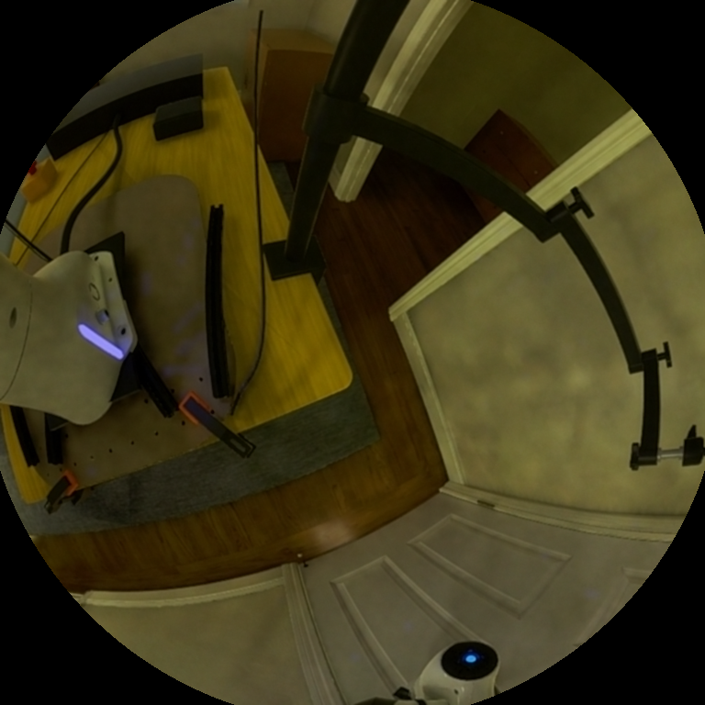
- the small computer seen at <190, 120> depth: 30 centimeters.
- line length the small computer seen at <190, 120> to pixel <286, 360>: 56 centimeters.
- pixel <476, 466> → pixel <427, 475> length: 28 centimeters.
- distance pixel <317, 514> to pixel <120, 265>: 113 centimeters.
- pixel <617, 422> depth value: 40 centimeters.
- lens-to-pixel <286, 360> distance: 30 centimeters.
